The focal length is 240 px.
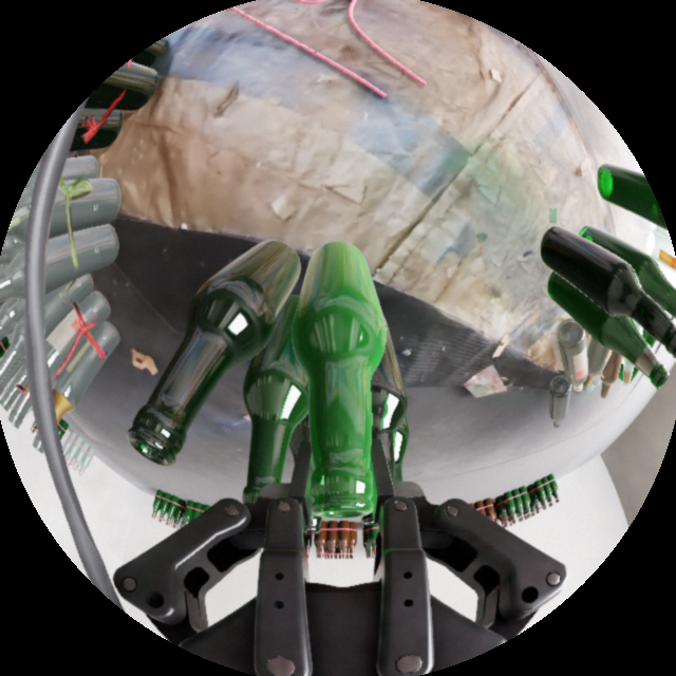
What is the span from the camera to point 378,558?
0.062 m

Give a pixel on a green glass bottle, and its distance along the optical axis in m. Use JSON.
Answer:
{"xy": [351, 339], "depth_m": 0.138}

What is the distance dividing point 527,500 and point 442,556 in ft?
6.473

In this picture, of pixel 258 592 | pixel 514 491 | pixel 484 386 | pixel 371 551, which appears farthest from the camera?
pixel 514 491

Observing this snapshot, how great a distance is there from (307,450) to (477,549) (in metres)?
0.083

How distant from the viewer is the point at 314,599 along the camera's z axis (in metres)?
0.035

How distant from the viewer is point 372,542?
107.5cm

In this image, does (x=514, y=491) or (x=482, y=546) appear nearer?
(x=482, y=546)

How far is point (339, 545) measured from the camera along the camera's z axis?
3.608 feet

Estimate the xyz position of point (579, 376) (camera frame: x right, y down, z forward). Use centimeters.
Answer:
(53.9, 8.6, 33.5)

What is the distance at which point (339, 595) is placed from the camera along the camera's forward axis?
3.7 centimetres

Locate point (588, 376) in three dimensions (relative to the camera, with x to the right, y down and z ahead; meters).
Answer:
(0.650, 0.100, 0.369)

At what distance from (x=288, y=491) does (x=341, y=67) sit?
353 millimetres

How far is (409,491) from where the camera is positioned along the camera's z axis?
78 millimetres

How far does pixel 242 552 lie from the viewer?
61 millimetres

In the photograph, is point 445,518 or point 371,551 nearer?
point 445,518

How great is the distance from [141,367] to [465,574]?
1.935ft

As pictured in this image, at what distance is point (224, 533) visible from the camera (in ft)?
0.173
